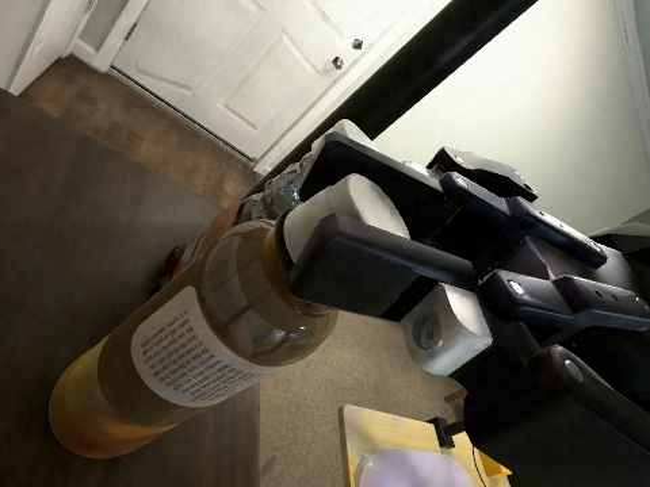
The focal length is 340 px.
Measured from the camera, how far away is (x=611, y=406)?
5.8 cm

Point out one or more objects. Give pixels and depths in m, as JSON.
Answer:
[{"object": "bottle", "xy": [199, 336], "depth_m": 0.092}]

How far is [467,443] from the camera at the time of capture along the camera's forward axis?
1083 millimetres

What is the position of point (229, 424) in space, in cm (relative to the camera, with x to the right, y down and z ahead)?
(-5.1, 10.0, 20.0)

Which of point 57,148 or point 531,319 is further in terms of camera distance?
point 57,148

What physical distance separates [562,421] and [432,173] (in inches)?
3.07

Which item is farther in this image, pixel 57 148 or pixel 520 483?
pixel 520 483

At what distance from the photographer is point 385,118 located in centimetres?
19.8

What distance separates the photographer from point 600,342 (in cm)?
8.5

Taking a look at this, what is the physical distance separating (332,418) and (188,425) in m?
1.69

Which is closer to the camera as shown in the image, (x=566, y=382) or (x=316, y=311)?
(x=566, y=382)

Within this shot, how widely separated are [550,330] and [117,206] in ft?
0.78

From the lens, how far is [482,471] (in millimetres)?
1051

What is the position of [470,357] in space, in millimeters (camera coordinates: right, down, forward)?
(31, 24, 69)

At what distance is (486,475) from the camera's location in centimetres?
104.8

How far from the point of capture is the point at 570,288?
0.08 meters

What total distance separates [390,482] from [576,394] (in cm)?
86.3

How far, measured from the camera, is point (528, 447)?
6.5 cm
